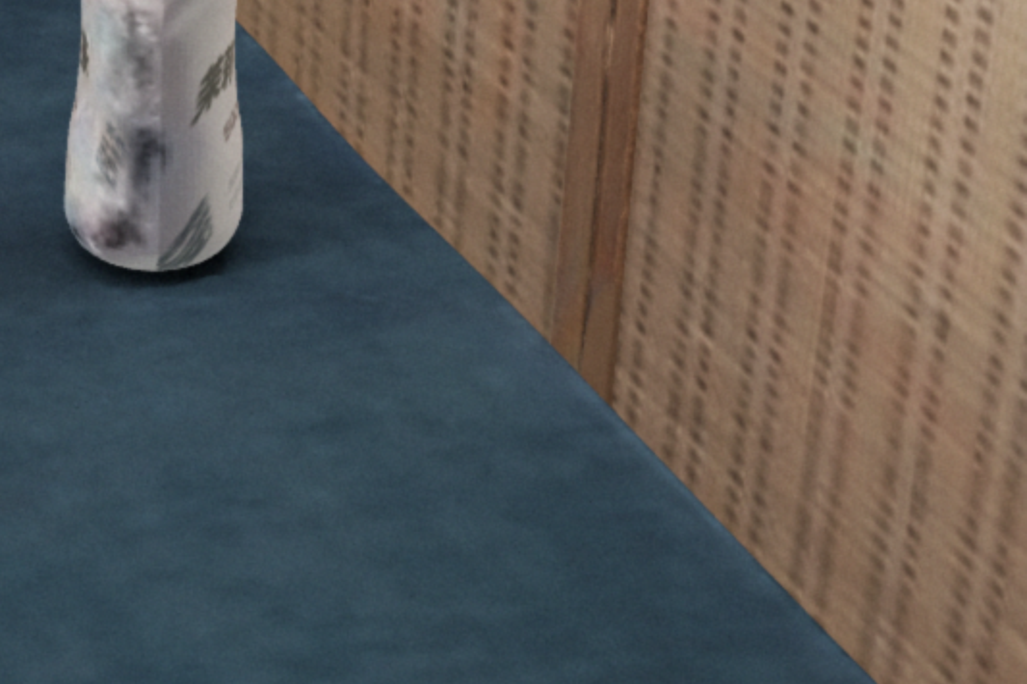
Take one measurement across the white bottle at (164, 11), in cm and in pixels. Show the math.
True size ≈ 5.4 cm
Opposite edges: (81, 10), (235, 13)
Apparent size = √((235 - 81)² + (13 - 10)²) = 154 px
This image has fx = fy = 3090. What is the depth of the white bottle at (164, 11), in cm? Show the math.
Distance from the camera = focal length · true size / apparent size = 3090 · 5.4 / 154 = 108.4 cm
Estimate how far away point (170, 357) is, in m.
1.062
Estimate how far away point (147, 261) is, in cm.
110.5
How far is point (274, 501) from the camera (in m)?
0.984
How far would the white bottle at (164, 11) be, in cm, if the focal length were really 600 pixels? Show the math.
Distance from the camera = focal length · true size / apparent size = 600 · 5.4 / 154 = 21.0 cm
